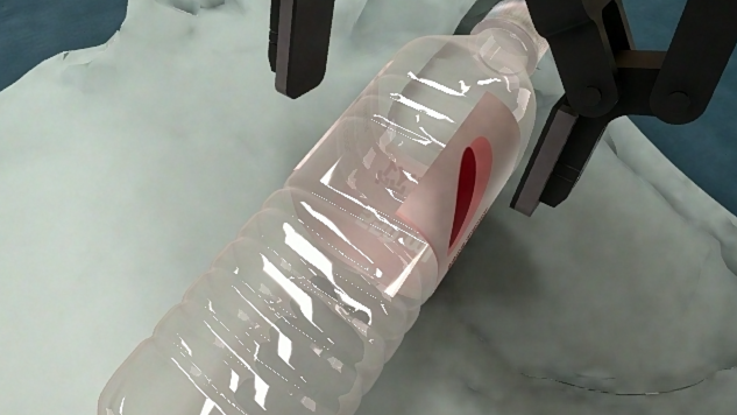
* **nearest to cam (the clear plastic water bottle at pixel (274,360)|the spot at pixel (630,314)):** the clear plastic water bottle at pixel (274,360)
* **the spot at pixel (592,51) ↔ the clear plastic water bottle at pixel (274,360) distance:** 11 cm
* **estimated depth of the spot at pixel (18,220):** 25 cm
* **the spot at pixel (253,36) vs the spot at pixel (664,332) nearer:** the spot at pixel (664,332)
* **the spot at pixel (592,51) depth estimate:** 14 cm
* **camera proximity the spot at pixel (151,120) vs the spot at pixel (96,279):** the spot at pixel (96,279)
